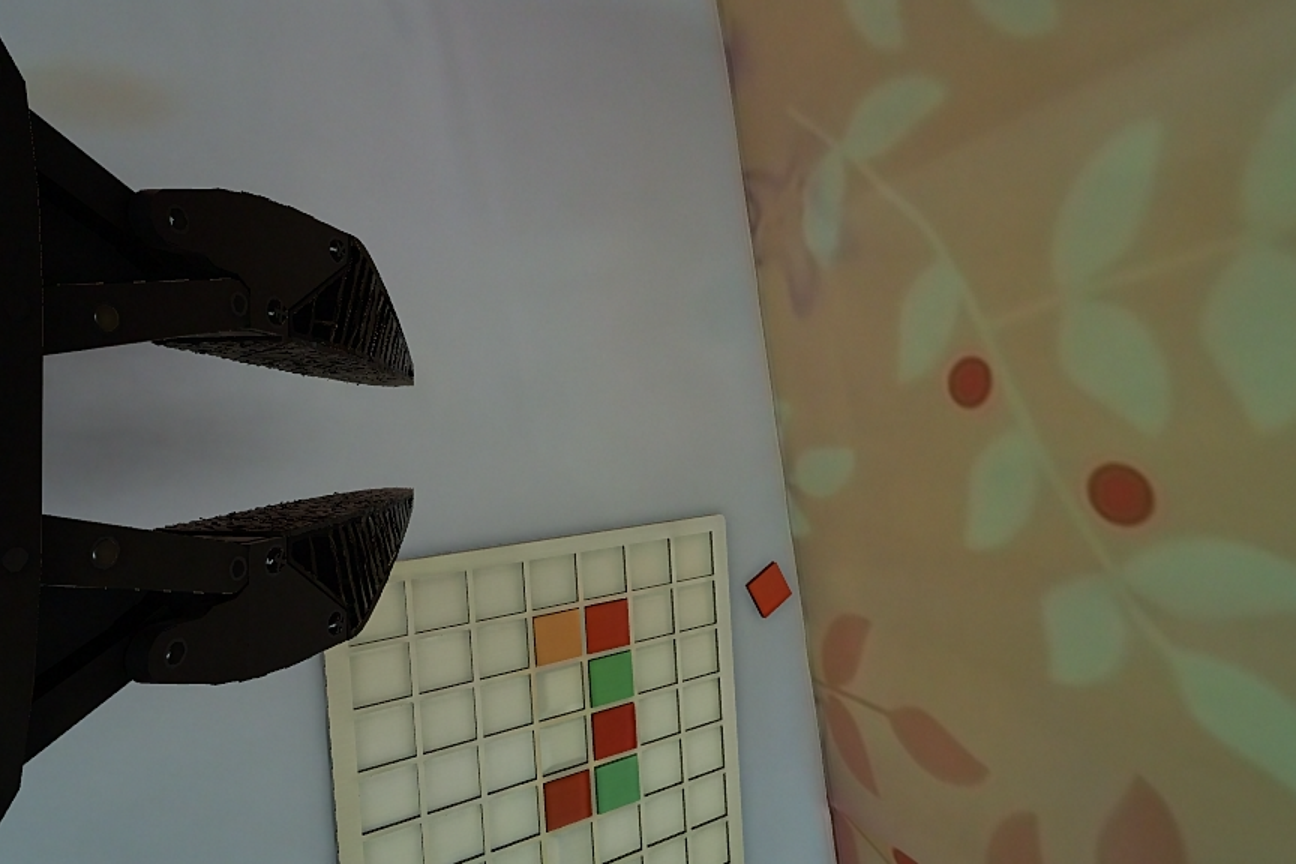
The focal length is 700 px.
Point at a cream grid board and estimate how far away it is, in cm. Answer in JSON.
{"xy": [435, 735], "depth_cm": 34.1}
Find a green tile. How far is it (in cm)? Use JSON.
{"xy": [624, 777], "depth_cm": 38.7}
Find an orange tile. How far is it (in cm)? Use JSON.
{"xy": [563, 632], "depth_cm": 37.0}
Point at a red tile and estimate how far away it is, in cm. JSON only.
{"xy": [617, 728], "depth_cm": 38.5}
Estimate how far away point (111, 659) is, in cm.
9.7
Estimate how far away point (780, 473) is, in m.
0.449
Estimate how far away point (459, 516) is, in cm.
35.0
